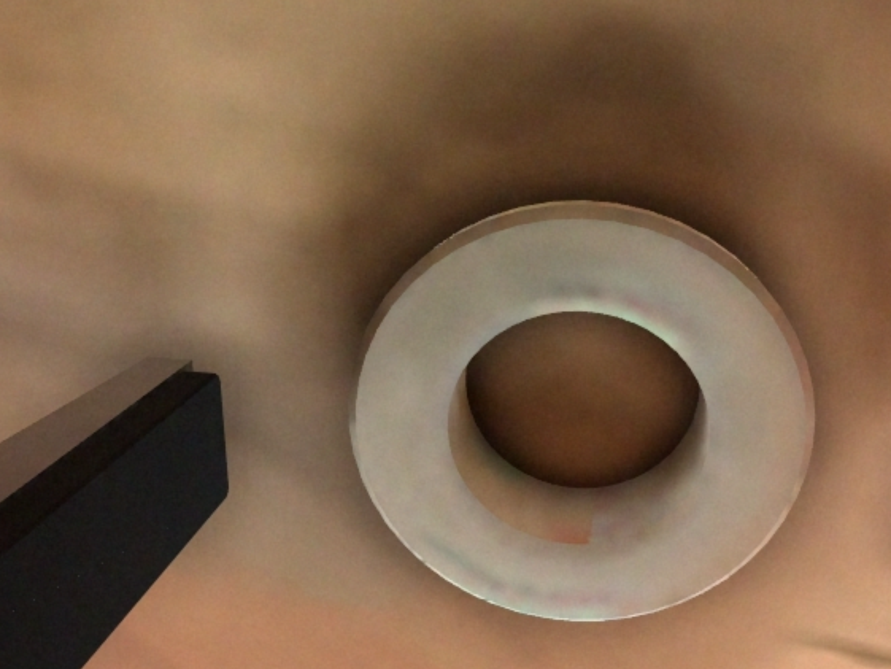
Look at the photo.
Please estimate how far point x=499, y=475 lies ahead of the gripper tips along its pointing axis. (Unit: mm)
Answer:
That'd be 6 millimeters.
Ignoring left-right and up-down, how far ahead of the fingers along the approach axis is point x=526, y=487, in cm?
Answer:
Point x=526, y=487 is 0.7 centimeters ahead.
